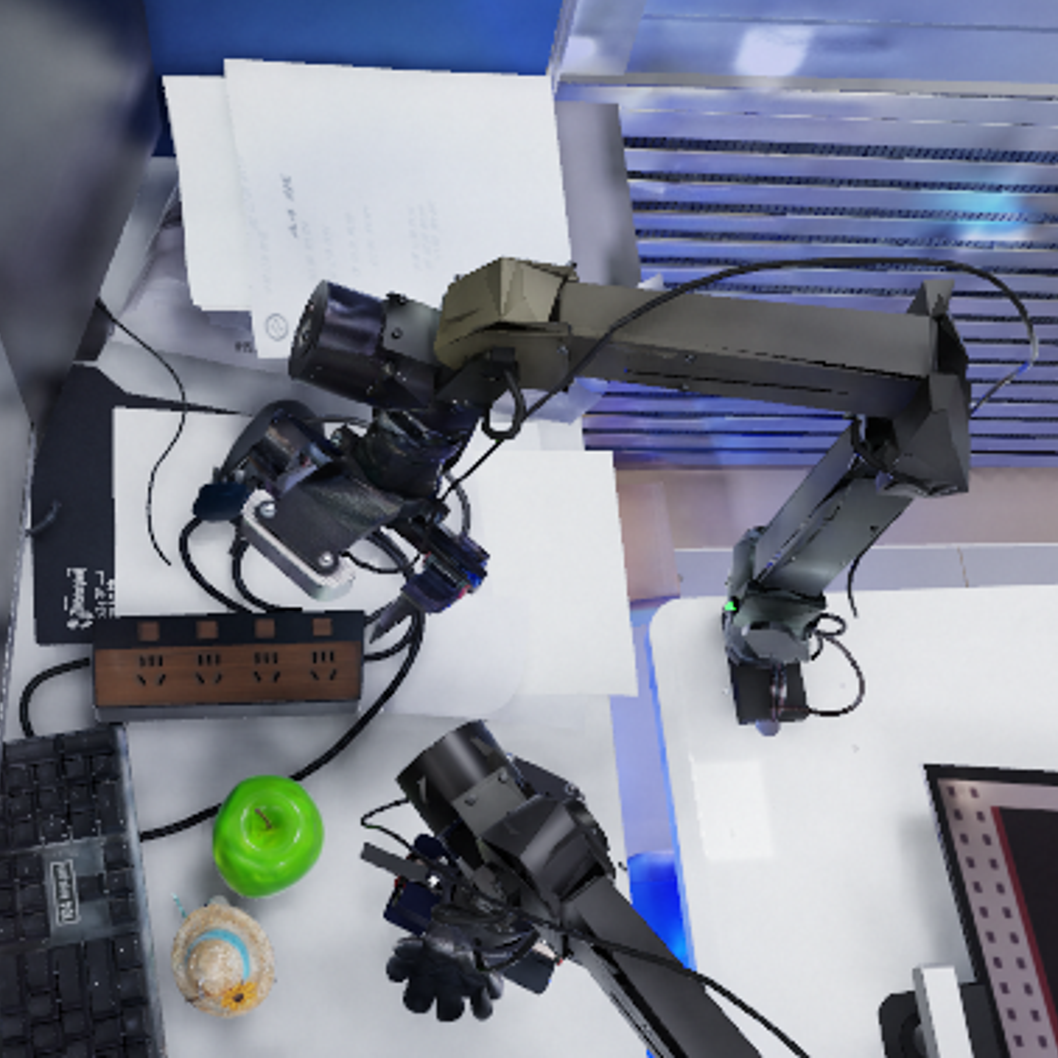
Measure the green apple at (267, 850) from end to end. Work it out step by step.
Physical size ≈ 8.2 cm
Opposite edges: (267, 776), (267, 898)
Size in the image = 898 - 776 = 122 px
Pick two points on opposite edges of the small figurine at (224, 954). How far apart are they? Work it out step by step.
Physical size ≈ 7.7 cm
Opposite edges: (221, 1015), (227, 901)
Size in the image = √((227 - 221)² + (1015 - 901)²) = 114 px
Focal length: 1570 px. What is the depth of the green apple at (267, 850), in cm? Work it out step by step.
Distance from the camera = focal length × physical size / size in the image = 1570 × 8.2 / 122 = 105.5 cm
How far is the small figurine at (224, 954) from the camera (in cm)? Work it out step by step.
Distance from the camera = focal length × physical size / size in the image = 1570 × 7.7 / 114 = 106.0 cm
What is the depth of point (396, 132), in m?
1.28
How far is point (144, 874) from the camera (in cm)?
108.5
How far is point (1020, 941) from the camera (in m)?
1.09
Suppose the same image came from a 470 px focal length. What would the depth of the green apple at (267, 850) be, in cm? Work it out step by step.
Distance from the camera = focal length × physical size / size in the image = 470 × 8.2 / 122 = 31.6 cm
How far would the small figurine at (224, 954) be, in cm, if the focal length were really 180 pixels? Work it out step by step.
Distance from the camera = focal length × physical size / size in the image = 180 × 7.7 / 114 = 12.2 cm
